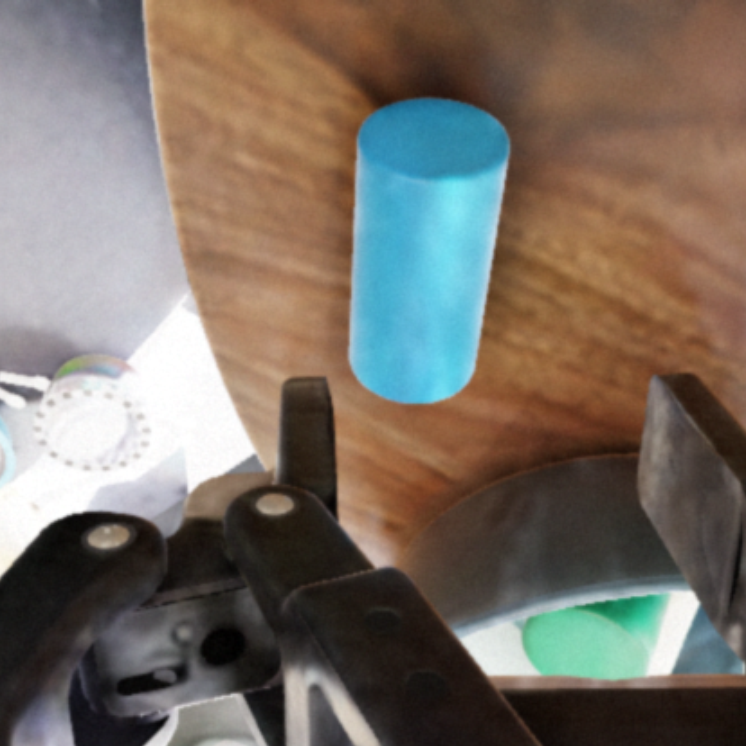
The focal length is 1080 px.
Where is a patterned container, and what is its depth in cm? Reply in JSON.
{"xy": [85, 426], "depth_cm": 130.3}
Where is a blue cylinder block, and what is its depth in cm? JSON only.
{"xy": [409, 218], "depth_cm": 20.6}
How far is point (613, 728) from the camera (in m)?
0.092
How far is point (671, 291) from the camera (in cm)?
25.7
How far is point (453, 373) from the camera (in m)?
0.238
